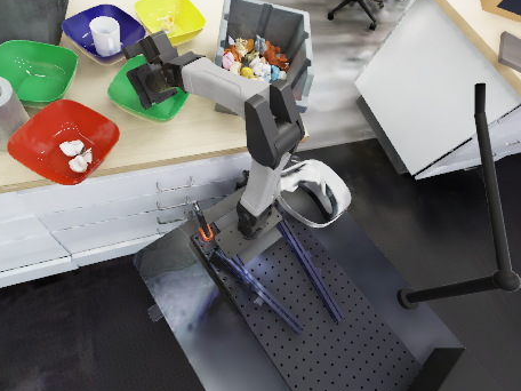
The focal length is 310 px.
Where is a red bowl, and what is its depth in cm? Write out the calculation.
Location: (74, 116)
Edge pixels: (40, 175), (86, 106)
Span in the image = √((86 - 40)² + (175 - 106)²) = 83 px
Actual span ≈ 19.6 cm
Depth = focal length · actual span / span in the image = 310 · 19.6 / 83 = 73.2 cm
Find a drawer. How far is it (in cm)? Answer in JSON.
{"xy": [237, 162], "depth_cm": 96.5}
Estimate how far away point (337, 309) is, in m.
0.80
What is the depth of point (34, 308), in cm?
134.5
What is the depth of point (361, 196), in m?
1.96
